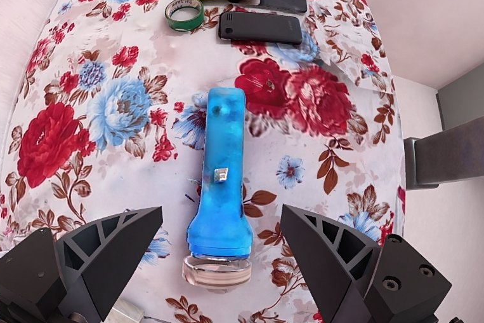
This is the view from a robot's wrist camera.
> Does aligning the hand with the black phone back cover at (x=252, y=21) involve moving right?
yes
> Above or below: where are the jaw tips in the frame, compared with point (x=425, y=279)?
above
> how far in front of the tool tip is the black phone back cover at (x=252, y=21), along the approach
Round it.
about 7 inches
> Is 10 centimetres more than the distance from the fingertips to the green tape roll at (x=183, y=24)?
no
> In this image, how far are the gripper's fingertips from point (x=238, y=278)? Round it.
about 3 inches
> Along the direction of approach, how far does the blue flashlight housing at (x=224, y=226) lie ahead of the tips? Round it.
about 2 inches
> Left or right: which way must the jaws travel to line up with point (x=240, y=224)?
right
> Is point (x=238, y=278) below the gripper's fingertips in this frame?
yes
